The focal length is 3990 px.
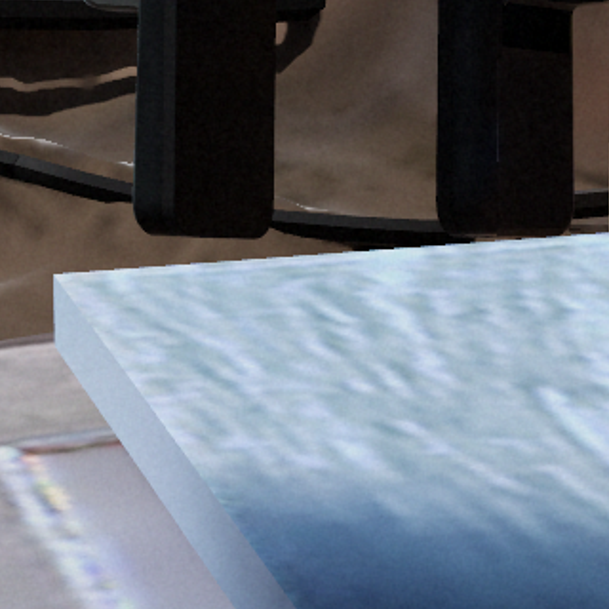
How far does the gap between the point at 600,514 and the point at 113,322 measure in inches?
2.58

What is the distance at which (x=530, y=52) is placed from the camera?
1.541ft

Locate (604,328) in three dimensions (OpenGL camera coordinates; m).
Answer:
(0.027, -0.002, -0.357)

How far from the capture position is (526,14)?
0.479 metres

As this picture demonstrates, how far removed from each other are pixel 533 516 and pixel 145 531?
2.19 inches

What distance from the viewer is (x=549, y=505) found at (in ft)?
1.023

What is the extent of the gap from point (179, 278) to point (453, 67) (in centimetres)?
9.9

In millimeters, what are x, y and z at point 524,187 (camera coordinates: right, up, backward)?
(26, 14, -469)

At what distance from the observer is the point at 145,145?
1.597 feet

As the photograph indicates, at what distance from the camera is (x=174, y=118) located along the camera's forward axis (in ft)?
1.589

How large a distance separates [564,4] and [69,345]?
12.3 centimetres

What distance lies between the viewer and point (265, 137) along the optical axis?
1.644 feet

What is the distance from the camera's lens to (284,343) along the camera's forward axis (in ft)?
1.158

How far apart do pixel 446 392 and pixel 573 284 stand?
0.117 ft

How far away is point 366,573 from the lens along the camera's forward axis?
0.975 ft

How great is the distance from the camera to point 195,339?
13.94 inches

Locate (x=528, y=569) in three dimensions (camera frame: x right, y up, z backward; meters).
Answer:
(0.017, -0.020, -0.298)
